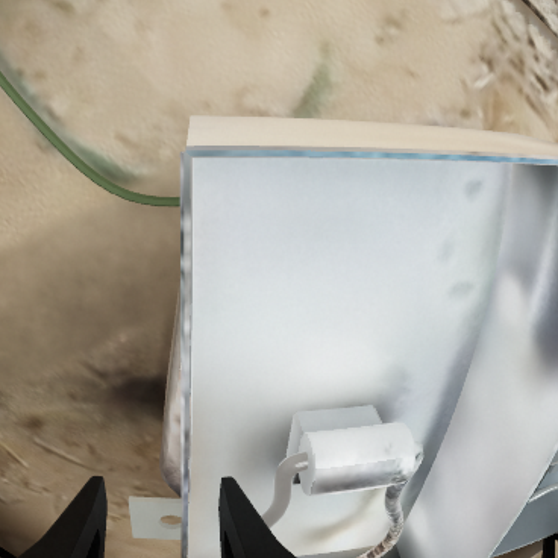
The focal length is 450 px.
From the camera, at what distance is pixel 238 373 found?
0.445ft

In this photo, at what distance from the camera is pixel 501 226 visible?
133 millimetres

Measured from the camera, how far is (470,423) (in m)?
0.15

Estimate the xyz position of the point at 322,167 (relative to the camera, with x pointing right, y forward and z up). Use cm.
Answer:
(1.2, 11.4, 2.8)

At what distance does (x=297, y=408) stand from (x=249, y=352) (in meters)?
0.03

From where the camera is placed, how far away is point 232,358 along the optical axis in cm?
13.3

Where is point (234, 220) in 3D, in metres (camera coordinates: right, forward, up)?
(-0.012, 0.116, 0.015)

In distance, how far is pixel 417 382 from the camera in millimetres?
150

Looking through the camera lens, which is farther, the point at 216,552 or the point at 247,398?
the point at 216,552

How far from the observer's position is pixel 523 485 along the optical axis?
0.380 ft

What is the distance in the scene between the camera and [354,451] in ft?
0.38

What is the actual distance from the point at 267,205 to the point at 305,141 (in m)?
0.04

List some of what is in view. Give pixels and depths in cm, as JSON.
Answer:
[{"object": "silver metal box", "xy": [307, 305], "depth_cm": 13.0}, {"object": "green wire", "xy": [72, 155], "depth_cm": 16.0}]

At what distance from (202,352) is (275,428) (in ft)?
0.13

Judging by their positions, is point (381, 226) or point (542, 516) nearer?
point (381, 226)

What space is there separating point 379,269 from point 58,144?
13.0 centimetres

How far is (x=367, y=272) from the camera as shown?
129mm
